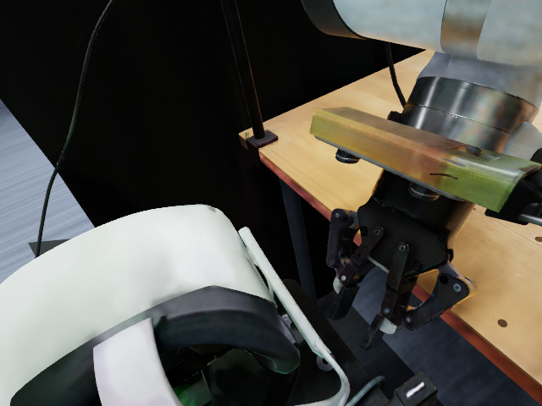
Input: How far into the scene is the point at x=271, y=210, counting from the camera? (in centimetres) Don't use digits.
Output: ninety-five centimetres
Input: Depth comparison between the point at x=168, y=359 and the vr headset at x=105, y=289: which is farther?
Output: the point at x=168, y=359
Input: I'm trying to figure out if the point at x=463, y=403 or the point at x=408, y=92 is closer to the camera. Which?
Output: the point at x=408, y=92
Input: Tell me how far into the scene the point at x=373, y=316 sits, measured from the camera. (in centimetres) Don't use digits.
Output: one hundred twenty-five centimetres
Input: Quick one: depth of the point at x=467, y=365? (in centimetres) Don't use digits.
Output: one hundred seven centimetres
